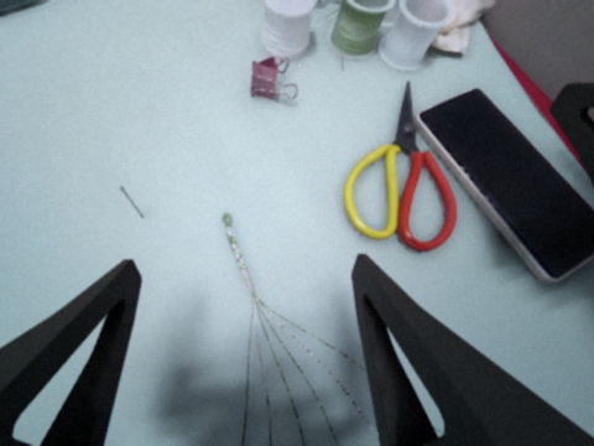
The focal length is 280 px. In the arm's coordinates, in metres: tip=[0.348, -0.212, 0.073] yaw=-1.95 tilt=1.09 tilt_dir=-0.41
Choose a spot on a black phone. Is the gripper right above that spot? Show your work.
Black phone: pixel (516, 185)
Spot straight below the gripper: (247, 289)
Error right in the picture ~ 0.215 m
Error up in the picture ~ 0.084 m
Picture right, in the arm's axes = (cos(yaw), sin(yaw)) = (cos(-1.95), sin(-1.95)) = (-0.370, -0.929)
Picture up, in the arm's axes = (-sin(yaw), cos(yaw)) = (0.929, -0.370)
Move = error right * picture right + error up * picture up = 0.215 * (-0.370, -0.929) + 0.084 * (0.929, -0.370) = (-0.002, -0.231) m
New position = tip + move = (0.348, -0.212) + (-0.002, -0.231) = (0.346, -0.443) m
Length of the move = sqrt((-0.002)**2 + (-0.231)**2) = 0.231 m
Lined up (within 0.02 m)? 0.231 >= 0.02, so no
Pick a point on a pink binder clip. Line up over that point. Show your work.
Pink binder clip: pixel (266, 88)
Spot straight below the gripper: (247, 289)
Error right in the picture ~ 0.012 m
Error up in the picture ~ 0.170 m
Picture right, in the arm's axes = (cos(yaw), sin(yaw)) = (cos(-1.95), sin(-1.95)) = (-0.370, -0.929)
Picture up, in the arm's axes = (-sin(yaw), cos(yaw)) = (0.929, -0.370)
Move = error right * picture right + error up * picture up = 0.012 * (-0.370, -0.929) + 0.170 * (0.929, -0.370) = (0.153, -0.074) m
New position = tip + move = (0.348, -0.212) + (0.153, -0.074) = (0.501, -0.286) m
Length of the move = sqrt(0.153**2 + (-0.074)**2) = 0.170 m
Lined up before moving (within 0.02 m)? 0.170 >= 0.02, so no
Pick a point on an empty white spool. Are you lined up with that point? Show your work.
Empty white spool: pixel (428, 20)
Spot straight below the gripper: (247, 289)
Error right in the picture ~ 0.163 m
Error up in the picture ~ 0.247 m
Picture right, in the arm's axes = (cos(yaw), sin(yaw)) = (cos(-1.95), sin(-1.95)) = (-0.370, -0.929)
Picture up, in the arm's axes = (-sin(yaw), cos(yaw)) = (0.929, -0.370)
Move = error right * picture right + error up * picture up = 0.163 * (-0.370, -0.929) + 0.247 * (0.929, -0.370) = (0.169, -0.243) m
New position = tip + move = (0.348, -0.212) + (0.169, -0.243) = (0.517, -0.455) m
Length of the move = sqrt(0.169**2 + (-0.243)**2) = 0.296 m
Lined up (within 0.02 m)? 0.296 >= 0.02, so no
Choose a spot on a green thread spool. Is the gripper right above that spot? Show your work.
Green thread spool: pixel (357, 14)
Spot straight below the gripper: (247, 289)
Error right in the picture ~ 0.089 m
Error up in the picture ~ 0.231 m
Picture right, in the arm's axes = (cos(yaw), sin(yaw)) = (cos(-1.95), sin(-1.95)) = (-0.370, -0.929)
Picture up, in the arm's axes = (-sin(yaw), cos(yaw)) = (0.929, -0.370)
Move = error right * picture right + error up * picture up = 0.089 * (-0.370, -0.929) + 0.231 * (0.929, -0.370) = (0.182, -0.168) m
New position = tip + move = (0.348, -0.212) + (0.182, -0.168) = (0.530, -0.380) m
Length of the move = sqrt(0.182**2 + (-0.168)**2) = 0.248 m
Lined up (within 0.02 m)? 0.248 >= 0.02, so no
